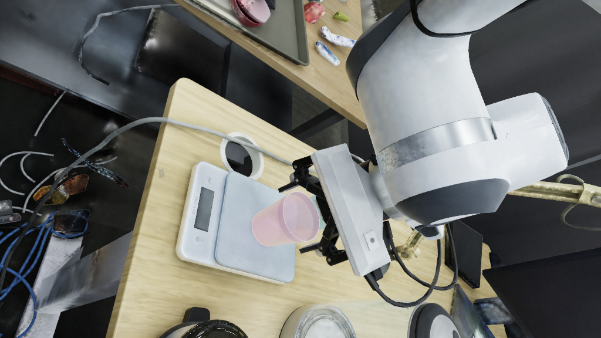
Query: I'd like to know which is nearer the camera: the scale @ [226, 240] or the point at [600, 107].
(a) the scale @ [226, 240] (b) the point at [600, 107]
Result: a
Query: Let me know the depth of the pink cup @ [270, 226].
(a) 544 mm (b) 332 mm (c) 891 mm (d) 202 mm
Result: a
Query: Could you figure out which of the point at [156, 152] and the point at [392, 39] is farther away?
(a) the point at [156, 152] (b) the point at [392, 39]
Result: a
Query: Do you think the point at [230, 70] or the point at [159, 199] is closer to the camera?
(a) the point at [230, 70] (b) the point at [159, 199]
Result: b
